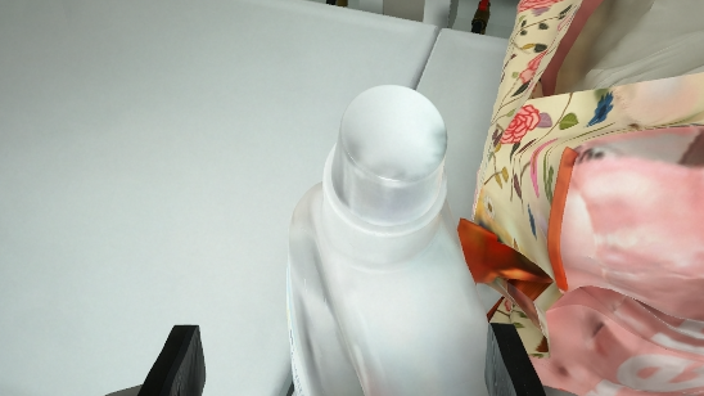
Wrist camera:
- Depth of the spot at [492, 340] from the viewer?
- Maybe 15.9 cm.
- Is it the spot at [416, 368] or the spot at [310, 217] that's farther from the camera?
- The spot at [310, 217] is the more distant one.
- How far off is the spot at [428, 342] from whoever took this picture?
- Estimated at 24.3 cm.
